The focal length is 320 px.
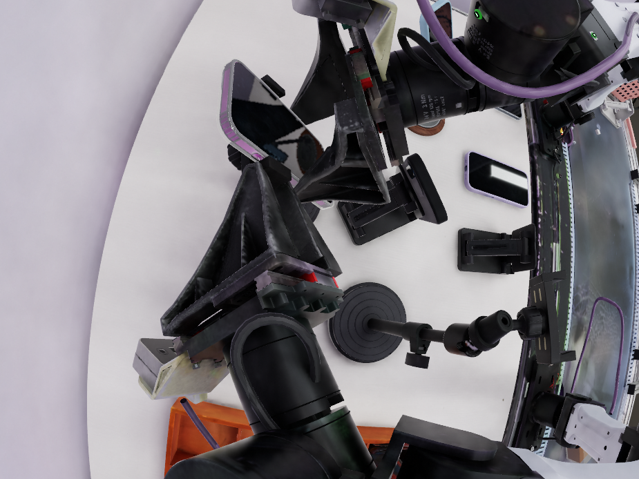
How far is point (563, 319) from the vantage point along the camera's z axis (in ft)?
1.68

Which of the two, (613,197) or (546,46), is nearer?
(546,46)

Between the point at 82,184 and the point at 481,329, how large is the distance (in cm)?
47.5

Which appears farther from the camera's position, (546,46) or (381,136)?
(381,136)

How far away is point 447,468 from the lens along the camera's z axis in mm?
111

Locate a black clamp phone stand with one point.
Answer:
[364,321]

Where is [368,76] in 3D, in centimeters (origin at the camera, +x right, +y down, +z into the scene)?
(2.6, -8.9, 16.1)

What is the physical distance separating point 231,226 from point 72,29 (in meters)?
0.30

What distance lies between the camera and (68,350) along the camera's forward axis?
1.135ft

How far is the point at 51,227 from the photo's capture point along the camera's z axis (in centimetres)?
29.2

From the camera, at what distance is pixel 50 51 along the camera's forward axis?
20.5cm

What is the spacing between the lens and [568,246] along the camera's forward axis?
0.54m

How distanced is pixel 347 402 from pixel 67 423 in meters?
0.43

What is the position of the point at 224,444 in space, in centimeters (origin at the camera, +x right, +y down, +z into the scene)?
(-13.4, 28.3, 37.4)

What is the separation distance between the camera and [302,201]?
0.27 metres

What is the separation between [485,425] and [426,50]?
1.890 ft

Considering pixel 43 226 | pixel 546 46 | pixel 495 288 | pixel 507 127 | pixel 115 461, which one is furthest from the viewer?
pixel 507 127

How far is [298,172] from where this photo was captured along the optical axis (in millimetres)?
250
